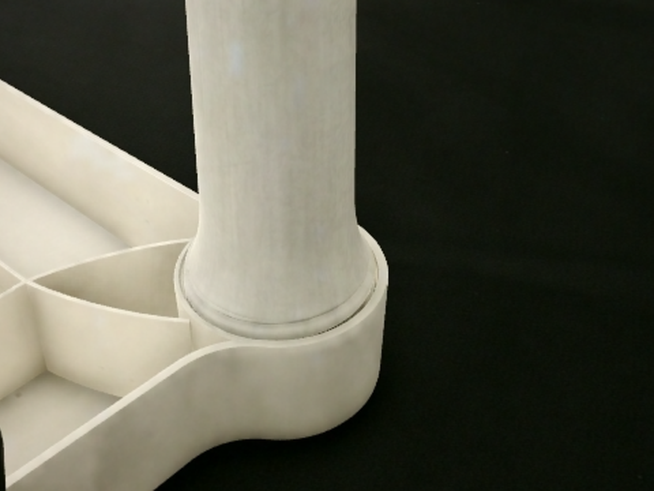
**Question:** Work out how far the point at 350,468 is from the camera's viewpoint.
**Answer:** 28.4 centimeters

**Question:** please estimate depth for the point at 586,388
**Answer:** 30.7 centimeters

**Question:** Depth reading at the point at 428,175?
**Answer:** 38.9 centimeters

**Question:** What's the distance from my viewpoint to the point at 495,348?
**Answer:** 32.0 centimeters

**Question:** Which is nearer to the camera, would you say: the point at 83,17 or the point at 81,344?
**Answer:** the point at 81,344

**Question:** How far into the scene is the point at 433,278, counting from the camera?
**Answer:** 34.4 centimeters

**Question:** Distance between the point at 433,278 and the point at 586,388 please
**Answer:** 6.4 centimeters

